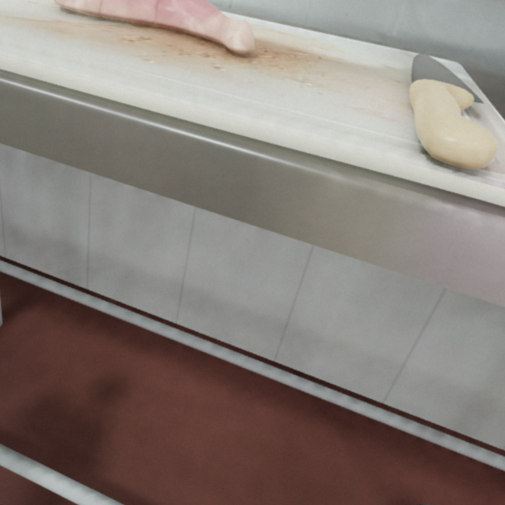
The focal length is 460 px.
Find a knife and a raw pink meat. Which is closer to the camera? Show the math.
Knife: pixel (437, 89), depth ≈ 27.7 cm
Raw pink meat: pixel (179, 18), depth ≈ 40.8 cm
Comparison: 27.7 < 40.8
Closer to the camera: knife
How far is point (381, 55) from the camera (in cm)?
49.1
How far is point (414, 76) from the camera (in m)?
0.356
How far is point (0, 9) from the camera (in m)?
0.381
